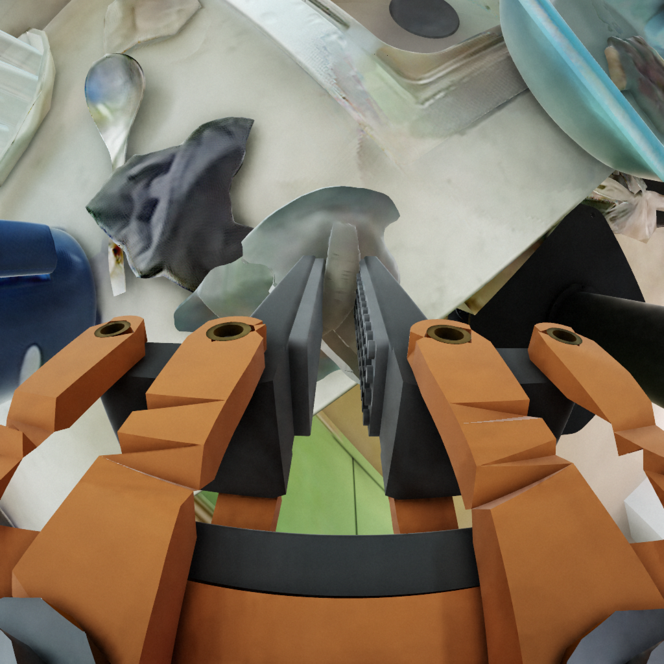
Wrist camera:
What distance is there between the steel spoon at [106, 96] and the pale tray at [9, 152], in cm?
Best guess: 13.9 cm.

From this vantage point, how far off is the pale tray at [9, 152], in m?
I'd estimate 0.197 m.

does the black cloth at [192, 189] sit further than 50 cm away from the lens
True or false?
false

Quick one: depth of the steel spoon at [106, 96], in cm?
About 19.4 cm.

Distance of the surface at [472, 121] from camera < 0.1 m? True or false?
false

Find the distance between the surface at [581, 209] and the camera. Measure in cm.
The depth is 57.1 cm.

